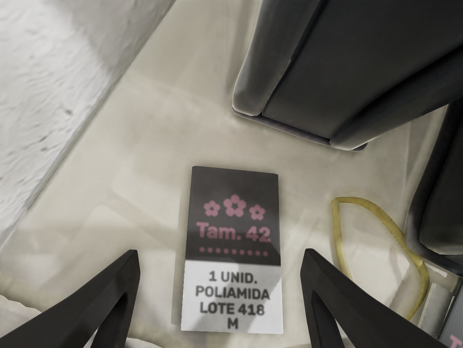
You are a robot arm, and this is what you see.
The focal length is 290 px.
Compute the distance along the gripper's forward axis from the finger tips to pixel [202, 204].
20 millimeters
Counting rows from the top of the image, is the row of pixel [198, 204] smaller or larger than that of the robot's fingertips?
smaller
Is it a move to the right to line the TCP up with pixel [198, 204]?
no
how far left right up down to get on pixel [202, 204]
9 millimeters left; 13 millimeters up
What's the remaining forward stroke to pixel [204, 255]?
7 millimeters
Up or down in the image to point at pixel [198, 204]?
up
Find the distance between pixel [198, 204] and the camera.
125 millimeters
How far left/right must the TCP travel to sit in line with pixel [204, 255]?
7 millimeters left
